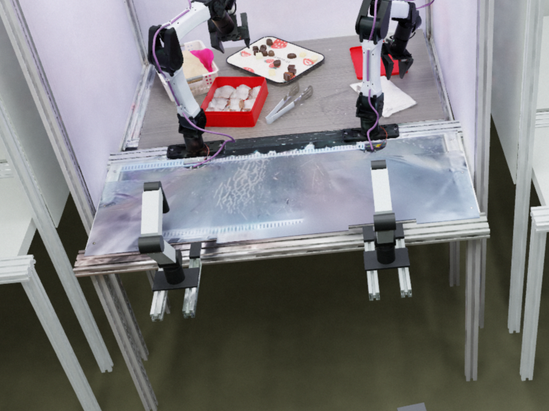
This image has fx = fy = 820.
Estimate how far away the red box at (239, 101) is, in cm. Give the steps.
Actual span ≈ 22.5 cm
Edge pixels: (202, 101), (264, 101)
Span in pixels = 264 - 202 = 62 px
Distance from the camera = focal length · actual span / span in pixels = 820 · 22.5 / 62 = 297.6 cm
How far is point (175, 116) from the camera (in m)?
3.053
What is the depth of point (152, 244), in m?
2.119
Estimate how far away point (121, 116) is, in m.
3.091
